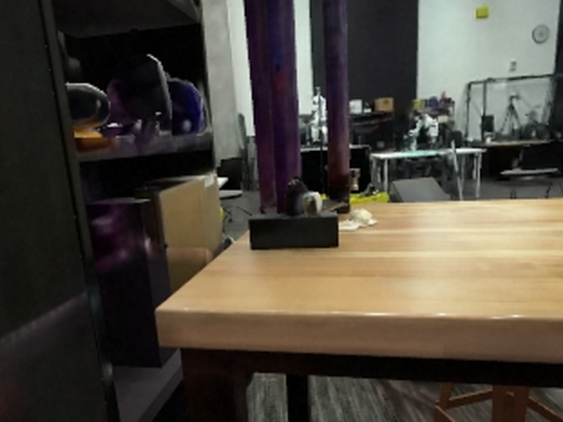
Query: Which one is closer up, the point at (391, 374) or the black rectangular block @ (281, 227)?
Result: the point at (391, 374)
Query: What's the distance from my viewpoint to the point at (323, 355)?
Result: ~41.1 cm
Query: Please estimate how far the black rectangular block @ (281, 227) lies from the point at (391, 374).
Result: ~24.2 cm
